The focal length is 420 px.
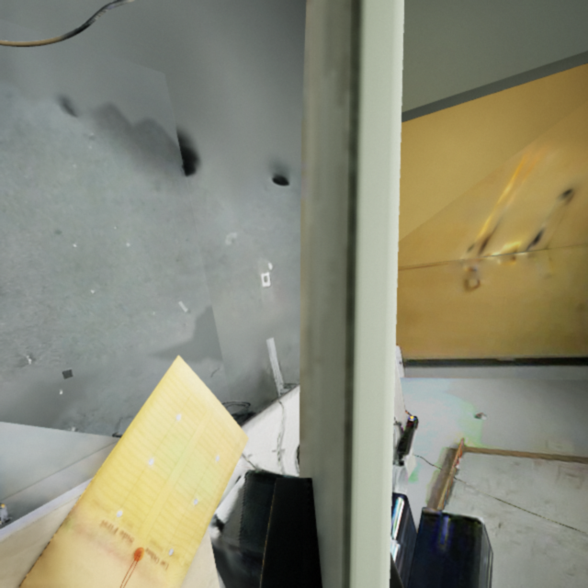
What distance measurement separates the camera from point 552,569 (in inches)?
56.06

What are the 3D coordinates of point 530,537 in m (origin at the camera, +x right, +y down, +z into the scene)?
(0.882, 0.910, 1.574)

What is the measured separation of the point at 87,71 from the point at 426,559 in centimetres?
186.7

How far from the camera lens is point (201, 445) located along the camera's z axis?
2.310 ft

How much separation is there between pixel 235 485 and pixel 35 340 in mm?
826

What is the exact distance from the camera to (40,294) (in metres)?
1.37

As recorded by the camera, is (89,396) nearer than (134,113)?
Yes

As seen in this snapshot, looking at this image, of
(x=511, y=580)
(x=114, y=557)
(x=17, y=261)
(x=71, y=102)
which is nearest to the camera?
(x=114, y=557)

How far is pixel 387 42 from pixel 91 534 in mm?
656

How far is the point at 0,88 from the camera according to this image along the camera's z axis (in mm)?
1326

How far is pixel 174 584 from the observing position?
63.3 centimetres

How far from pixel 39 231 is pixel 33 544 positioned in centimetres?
115.9

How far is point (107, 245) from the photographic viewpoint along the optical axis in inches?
62.70

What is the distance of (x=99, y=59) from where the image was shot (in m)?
1.64

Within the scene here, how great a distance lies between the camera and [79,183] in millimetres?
1519

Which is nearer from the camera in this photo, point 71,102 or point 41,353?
point 41,353

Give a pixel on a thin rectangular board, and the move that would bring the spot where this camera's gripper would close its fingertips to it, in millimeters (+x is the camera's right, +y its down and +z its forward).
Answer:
(338, 139), offset (-1, -53, -41)

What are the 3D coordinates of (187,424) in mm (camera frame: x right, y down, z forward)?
(-172, 212, 683)
